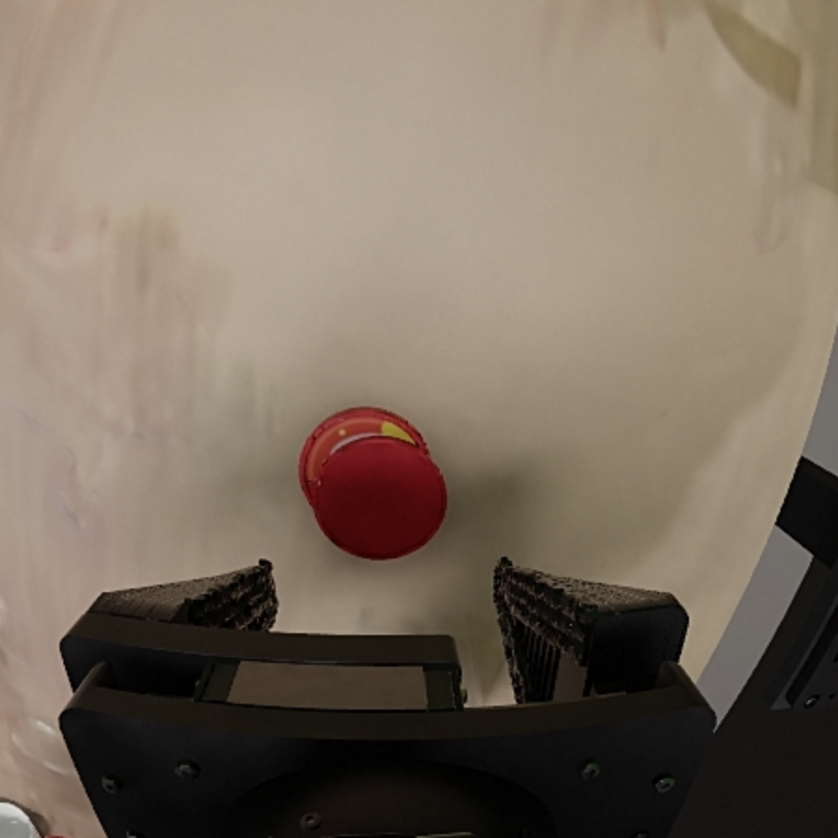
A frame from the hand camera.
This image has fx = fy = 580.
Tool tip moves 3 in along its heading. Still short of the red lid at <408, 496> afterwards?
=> no
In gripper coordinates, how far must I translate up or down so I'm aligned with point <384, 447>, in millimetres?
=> It's 32 mm up in the gripper's frame.
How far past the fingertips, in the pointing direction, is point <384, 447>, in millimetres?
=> Estimated 42 mm.
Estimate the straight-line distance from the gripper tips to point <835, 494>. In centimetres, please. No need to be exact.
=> 29 cm, roughly.
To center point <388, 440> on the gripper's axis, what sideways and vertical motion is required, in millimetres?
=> It's 1 mm right and 36 mm up in the gripper's frame.
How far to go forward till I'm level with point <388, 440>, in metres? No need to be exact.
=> 0.04 m.
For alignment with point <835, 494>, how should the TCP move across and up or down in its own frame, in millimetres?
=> You'd move 271 mm right and 24 mm down.
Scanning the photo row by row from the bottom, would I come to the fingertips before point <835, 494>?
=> Yes.
